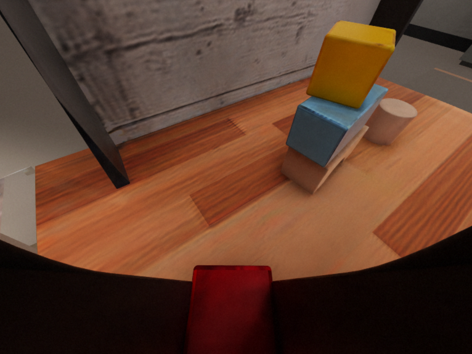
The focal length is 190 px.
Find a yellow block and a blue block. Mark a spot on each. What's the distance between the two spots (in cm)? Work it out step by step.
Yellow block: pixel (363, 49), depth ≈ 8.5 cm
Blue block: pixel (321, 121), depth ≈ 9.9 cm
Gap in the image plane ≈ 3.0 cm
Depth gap = 9.9 - 8.5 = 1.4 cm
Distance = √(gap in the image plane² + depth gap²) = √(3.0² + 1.4²) = 3.3 cm
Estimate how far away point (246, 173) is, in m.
0.15
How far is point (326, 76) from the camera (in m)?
0.10
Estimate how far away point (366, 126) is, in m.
0.14
